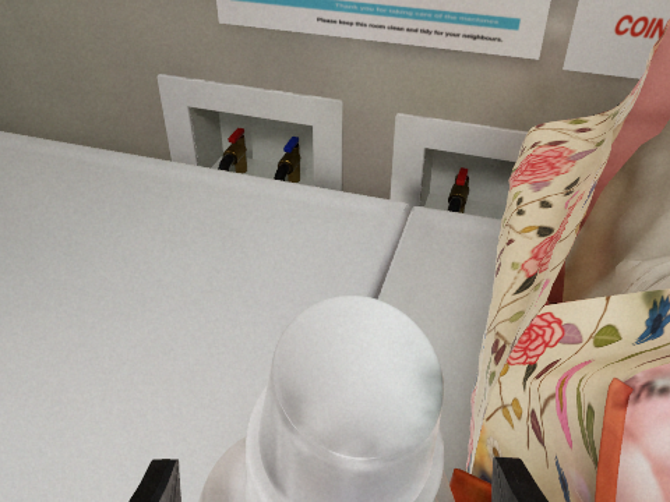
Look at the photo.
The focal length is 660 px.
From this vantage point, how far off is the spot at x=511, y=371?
around 0.301 metres
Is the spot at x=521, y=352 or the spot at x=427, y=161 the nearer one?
the spot at x=521, y=352
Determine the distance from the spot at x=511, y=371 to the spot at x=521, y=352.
around 0.014 metres
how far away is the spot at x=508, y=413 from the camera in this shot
around 0.307 metres
